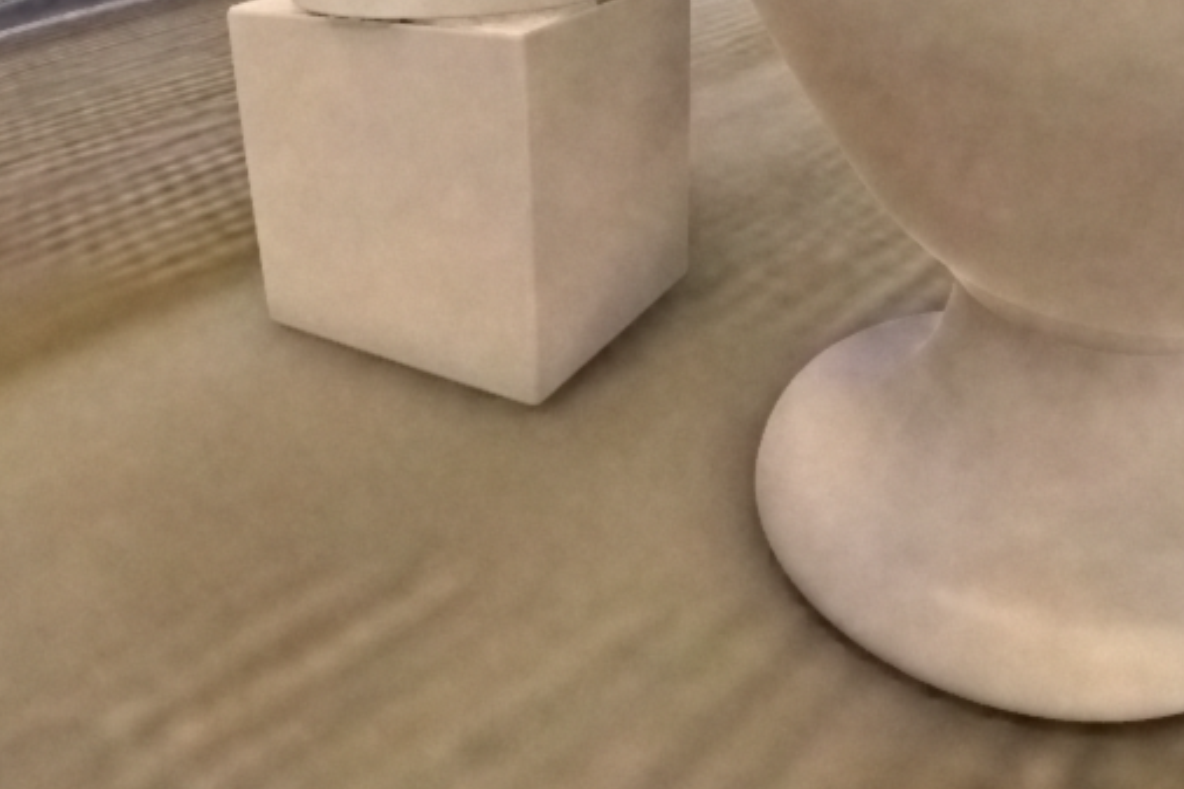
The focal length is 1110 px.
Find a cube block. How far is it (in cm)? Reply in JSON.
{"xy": [504, 172], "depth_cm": 7.9}
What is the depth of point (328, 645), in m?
0.064
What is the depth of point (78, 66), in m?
0.205
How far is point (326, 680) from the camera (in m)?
0.062
